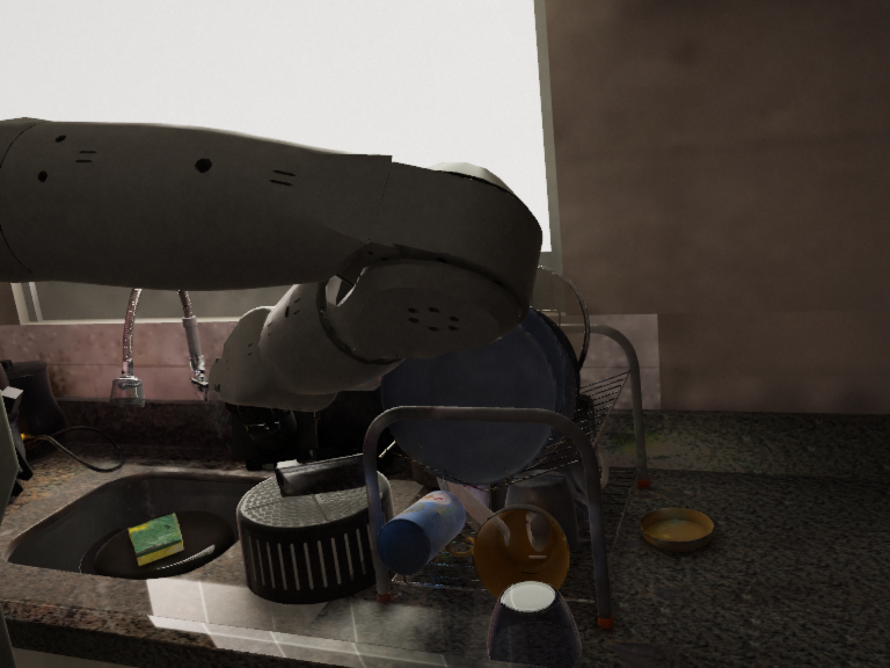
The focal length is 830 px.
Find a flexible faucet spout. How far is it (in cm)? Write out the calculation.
Position in the image: (131, 390)
Edges: (127, 305), (127, 407)
Apparent size = 407 − 305 = 102 px
Actual size ≈ 16.7 cm
Depth = focal length × actual size / apparent size = 830 × 16.7 / 102 = 135.9 cm
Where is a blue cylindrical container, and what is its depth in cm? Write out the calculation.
Position in the image: (409, 549)
Edges: (402, 511), (439, 551)
Apparent size = √((439 − 402)² + (551 − 511)²) = 54 px
Actual size ≈ 6.4 cm
Depth = focal length × actual size / apparent size = 830 × 6.4 / 54 = 98.4 cm
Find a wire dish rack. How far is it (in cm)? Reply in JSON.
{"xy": [372, 498], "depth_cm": 97.1}
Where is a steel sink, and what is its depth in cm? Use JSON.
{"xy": [239, 478], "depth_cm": 144.5}
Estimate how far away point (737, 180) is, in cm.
116.7
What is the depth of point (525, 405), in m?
0.971
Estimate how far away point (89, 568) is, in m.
1.283
